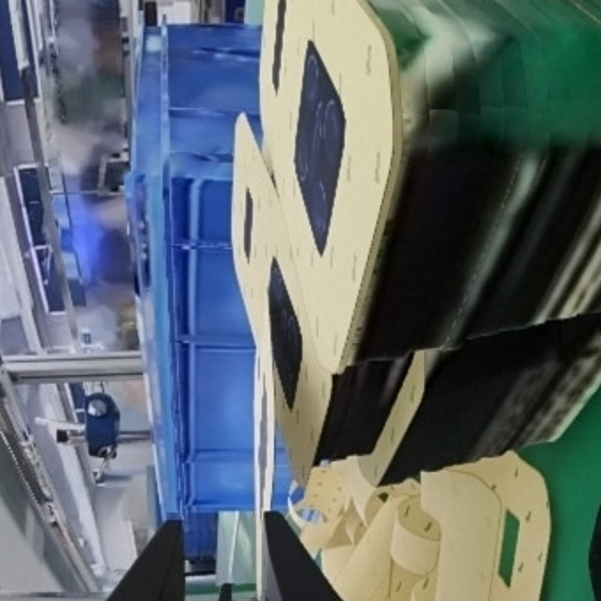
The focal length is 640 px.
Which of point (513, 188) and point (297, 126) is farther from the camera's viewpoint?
point (297, 126)

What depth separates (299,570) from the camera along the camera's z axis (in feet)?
0.27

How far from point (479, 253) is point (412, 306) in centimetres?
1.9

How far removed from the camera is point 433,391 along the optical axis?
177mm

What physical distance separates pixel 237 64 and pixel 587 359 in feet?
1.40

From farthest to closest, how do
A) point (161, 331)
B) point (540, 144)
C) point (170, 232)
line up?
point (161, 331)
point (170, 232)
point (540, 144)

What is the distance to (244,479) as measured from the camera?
2.097ft

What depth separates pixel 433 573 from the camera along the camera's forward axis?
0.28 metres

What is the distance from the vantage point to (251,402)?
0.54m

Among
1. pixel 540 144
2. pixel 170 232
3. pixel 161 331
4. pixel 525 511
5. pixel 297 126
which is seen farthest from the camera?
pixel 161 331

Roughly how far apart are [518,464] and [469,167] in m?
0.19

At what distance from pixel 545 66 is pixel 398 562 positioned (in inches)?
10.05

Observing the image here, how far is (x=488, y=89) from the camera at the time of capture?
0.11 meters

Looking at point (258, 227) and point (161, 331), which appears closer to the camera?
point (258, 227)

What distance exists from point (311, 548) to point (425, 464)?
0.27 metres

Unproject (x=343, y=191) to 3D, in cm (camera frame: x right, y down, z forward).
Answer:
(0.9, -2.3, 13.5)

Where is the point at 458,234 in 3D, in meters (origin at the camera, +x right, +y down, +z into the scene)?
(0.032, -0.013, 0.125)

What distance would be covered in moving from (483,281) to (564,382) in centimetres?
8.2

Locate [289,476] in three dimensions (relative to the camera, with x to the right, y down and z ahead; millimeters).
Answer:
(-10, 181, 639)

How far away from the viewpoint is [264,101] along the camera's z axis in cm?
23.5

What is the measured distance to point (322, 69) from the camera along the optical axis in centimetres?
14.5

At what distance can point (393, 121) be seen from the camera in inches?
4.06
